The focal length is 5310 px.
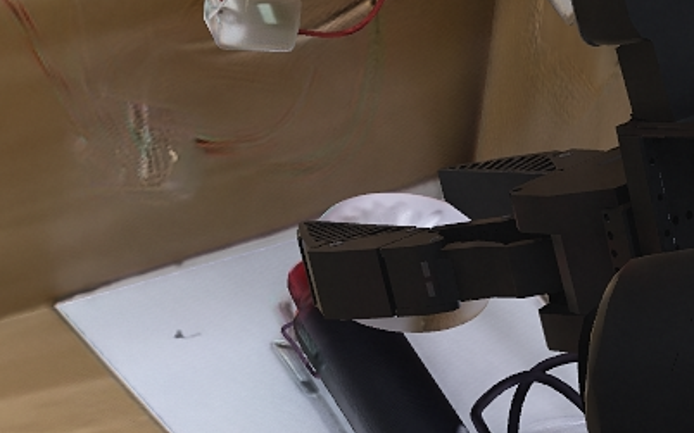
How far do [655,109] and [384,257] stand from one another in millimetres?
143

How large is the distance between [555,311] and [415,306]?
0.059 meters

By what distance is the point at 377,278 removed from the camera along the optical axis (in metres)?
1.787

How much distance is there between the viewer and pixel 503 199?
1864 mm

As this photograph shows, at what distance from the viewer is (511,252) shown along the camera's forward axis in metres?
1.748

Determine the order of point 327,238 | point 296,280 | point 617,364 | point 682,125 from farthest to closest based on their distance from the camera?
point 296,280, point 327,238, point 682,125, point 617,364

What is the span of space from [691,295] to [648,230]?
0.138 m

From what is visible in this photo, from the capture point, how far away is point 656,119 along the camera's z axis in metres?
1.680

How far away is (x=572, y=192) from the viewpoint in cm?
171.7

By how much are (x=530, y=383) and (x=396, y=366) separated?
0.059 meters

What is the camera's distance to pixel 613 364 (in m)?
1.560

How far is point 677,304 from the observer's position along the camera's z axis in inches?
61.35

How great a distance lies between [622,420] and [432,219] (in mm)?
331

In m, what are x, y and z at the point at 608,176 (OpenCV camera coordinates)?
(0.085, -0.013, 1.727)

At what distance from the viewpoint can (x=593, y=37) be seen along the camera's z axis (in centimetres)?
168.7

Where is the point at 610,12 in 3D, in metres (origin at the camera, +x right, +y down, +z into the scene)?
(0.083, -0.064, 1.674)

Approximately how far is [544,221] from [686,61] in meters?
0.082

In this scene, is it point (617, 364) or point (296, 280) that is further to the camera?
point (296, 280)

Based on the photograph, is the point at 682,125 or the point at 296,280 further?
the point at 296,280

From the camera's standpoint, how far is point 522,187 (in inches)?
68.74

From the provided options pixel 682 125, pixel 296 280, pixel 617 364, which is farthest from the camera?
pixel 296 280

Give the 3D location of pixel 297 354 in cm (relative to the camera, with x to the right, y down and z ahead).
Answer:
(-2.1, 5.9, 228.2)
